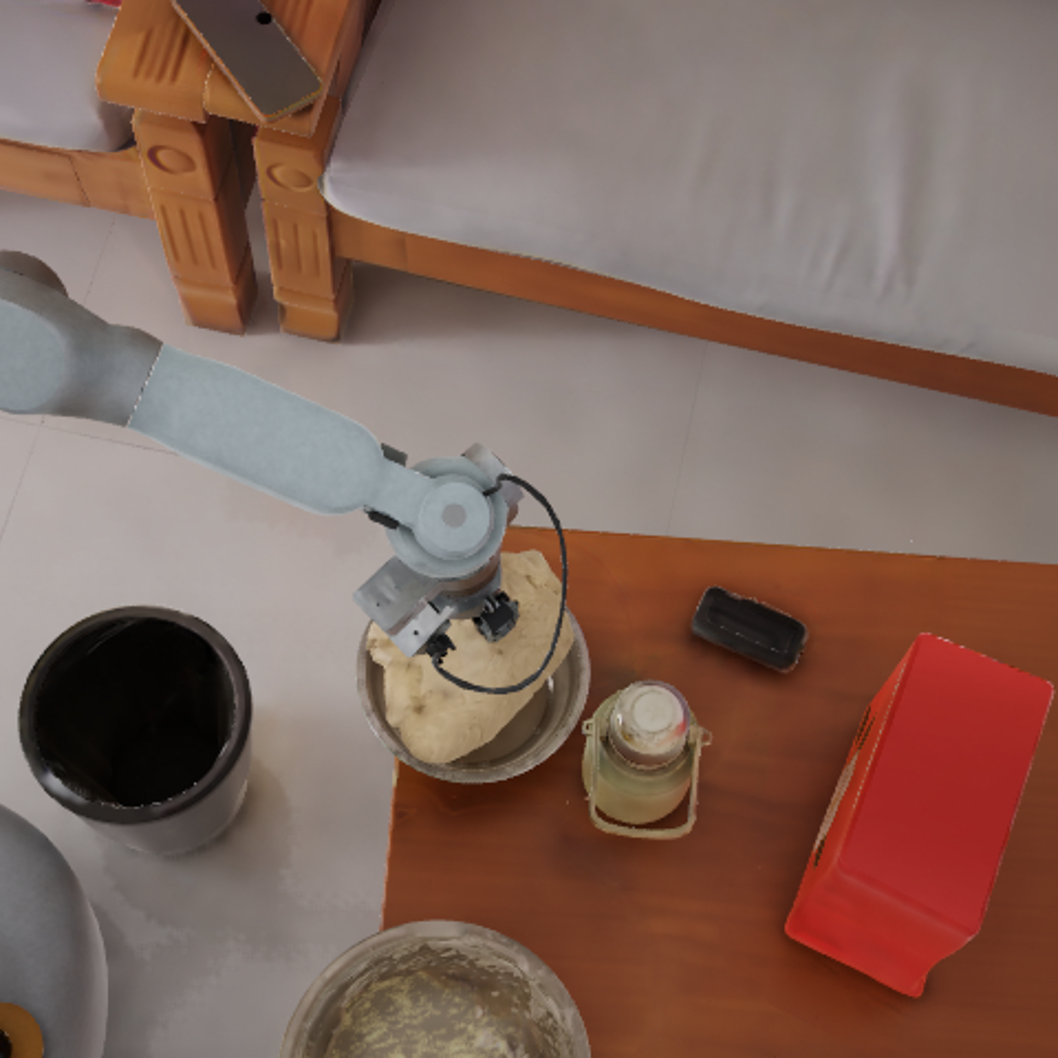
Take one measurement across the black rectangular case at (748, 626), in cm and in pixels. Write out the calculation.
True span ≈ 11.2 cm
Endpoints: (698, 605), (804, 651)
Span in pixels = √((804 - 698)² + (651 - 605)²) = 116 px
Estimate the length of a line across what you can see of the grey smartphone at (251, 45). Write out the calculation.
True span ≈ 8.0 cm
Endpoints: (220, 69), (279, 24)
Span in pixels = √((279 - 220)² + (69 - 24)²) = 74 px
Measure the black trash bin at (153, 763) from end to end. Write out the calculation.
True span ≈ 26.6 cm
Endpoints: (135, 603), (135, 848)
Span in pixels = 848 - 603 = 245 px
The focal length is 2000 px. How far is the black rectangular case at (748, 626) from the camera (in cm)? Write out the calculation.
Distance = focal length × true span / span in pixels = 2000 × 11.2 / 116 = 193.1 cm
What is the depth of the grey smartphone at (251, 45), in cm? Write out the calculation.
Distance = focal length × true span / span in pixels = 2000 × 8.0 / 74 = 216.2 cm
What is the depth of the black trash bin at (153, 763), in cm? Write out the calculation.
Distance = focal length × true span / span in pixels = 2000 × 26.6 / 245 = 217.1 cm
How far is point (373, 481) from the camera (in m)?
1.496
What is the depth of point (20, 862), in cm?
203.7
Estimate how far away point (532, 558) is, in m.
1.858
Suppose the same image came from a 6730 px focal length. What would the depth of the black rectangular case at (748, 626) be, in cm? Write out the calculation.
Distance = focal length × true span / span in pixels = 6730 × 11.2 / 116 = 649.8 cm
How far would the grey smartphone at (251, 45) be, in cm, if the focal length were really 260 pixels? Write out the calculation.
Distance = focal length × true span / span in pixels = 260 × 8.0 / 74 = 28.1 cm
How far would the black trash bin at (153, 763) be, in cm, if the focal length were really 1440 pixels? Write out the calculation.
Distance = focal length × true span / span in pixels = 1440 × 26.6 / 245 = 156.3 cm
